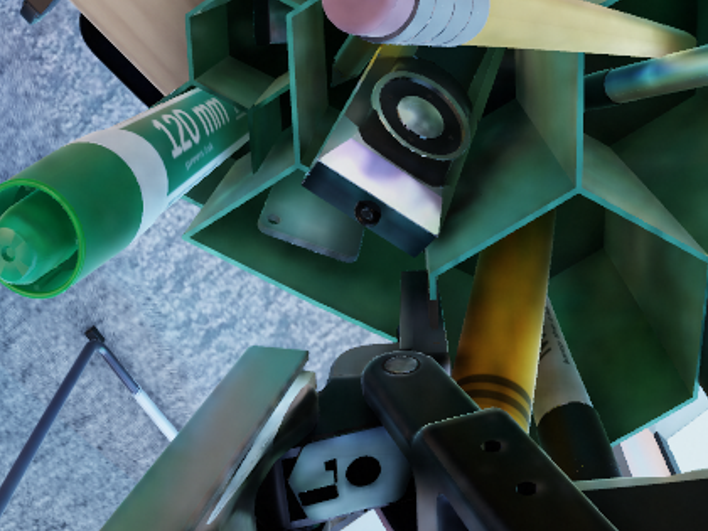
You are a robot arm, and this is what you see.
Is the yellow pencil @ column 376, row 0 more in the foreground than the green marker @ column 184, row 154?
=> yep
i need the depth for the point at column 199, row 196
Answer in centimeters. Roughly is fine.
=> approx. 20 cm
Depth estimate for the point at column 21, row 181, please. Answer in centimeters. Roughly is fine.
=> approx. 11 cm
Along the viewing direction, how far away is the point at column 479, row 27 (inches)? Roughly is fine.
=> approx. 3 in
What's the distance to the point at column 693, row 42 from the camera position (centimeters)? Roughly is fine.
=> approx. 19 cm
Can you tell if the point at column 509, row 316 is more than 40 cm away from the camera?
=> nope
